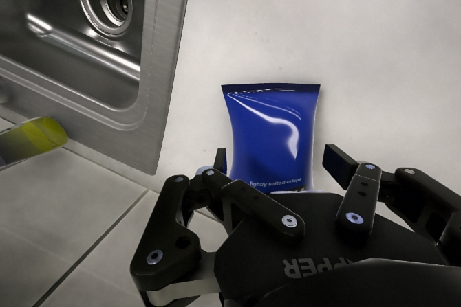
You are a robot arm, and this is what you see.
- Aim at point (254, 69) image vertical direction: up
- the dish soap bottle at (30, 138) sideways correction: 36 centimeters left
- gripper lateral delta to point (82, 147): 33 centimeters left
- point (270, 76) distance from fingertips: 9 centimeters
